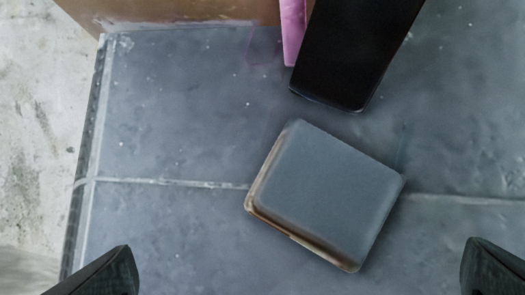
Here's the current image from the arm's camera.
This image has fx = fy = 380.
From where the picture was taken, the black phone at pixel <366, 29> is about 27.2 cm away.
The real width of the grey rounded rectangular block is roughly 10.5 cm.
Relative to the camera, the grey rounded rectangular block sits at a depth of 29.9 cm.
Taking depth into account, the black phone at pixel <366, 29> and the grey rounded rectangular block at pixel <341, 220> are 14.4 cm apart.
